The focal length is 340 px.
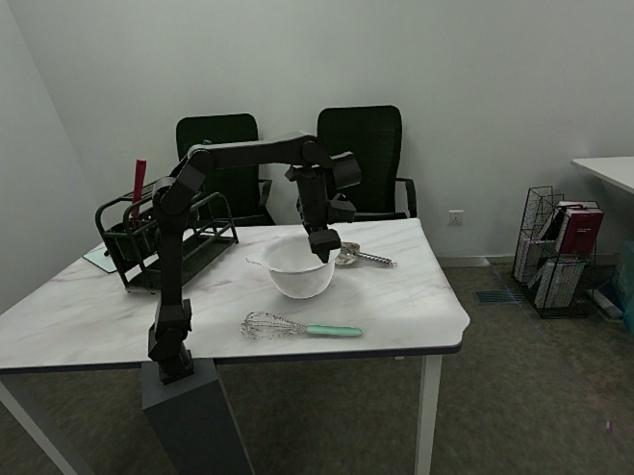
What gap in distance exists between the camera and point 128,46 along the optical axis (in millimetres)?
2008

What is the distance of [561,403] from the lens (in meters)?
1.246

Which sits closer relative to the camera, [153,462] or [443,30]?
[153,462]

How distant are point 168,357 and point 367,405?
980 mm

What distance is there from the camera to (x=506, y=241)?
2.121 m

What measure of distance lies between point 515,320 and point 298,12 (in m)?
1.949

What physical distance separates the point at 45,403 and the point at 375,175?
6.265ft

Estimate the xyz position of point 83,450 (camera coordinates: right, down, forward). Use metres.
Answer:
(-0.893, 0.840, 1.402)

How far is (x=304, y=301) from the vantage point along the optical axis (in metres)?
0.928

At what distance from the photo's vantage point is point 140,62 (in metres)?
2.031

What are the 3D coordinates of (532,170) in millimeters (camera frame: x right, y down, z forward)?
(1295, -392, 1904)

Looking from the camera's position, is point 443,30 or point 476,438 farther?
point 443,30

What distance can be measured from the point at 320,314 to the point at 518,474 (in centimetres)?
94.0

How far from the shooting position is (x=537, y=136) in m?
1.822

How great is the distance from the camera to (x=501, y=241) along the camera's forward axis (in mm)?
2126

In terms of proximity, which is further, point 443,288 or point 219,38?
point 219,38

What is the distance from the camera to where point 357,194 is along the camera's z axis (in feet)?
6.529
